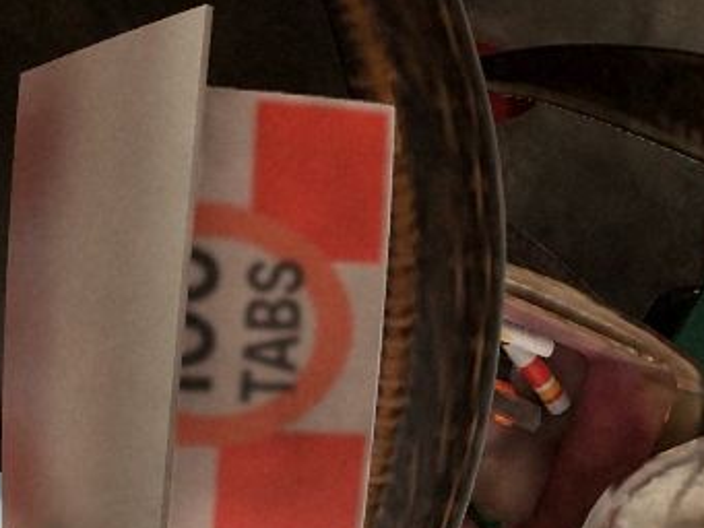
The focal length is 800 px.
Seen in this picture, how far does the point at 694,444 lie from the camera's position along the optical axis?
502 mm

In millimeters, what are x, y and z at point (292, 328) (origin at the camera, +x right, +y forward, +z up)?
(-11, 145, -12)

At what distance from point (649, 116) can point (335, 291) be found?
0.35 m

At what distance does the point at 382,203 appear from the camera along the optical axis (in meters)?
0.15

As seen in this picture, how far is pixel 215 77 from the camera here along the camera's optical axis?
27.5 centimetres

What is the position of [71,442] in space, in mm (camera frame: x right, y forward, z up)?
(-44, 117, -28)

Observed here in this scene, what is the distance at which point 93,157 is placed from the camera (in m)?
0.12

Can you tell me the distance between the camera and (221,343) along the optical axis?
0.14 meters

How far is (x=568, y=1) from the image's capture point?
1.05 m

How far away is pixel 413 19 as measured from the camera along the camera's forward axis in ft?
0.94

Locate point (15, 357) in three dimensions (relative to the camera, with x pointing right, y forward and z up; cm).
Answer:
(-6.0, 13.2, -1.6)

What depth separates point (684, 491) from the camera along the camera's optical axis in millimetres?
491

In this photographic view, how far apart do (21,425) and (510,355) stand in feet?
1.67

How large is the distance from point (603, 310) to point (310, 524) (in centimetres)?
38.0

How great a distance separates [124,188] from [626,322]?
44.0cm

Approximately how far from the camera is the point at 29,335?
0.421 ft
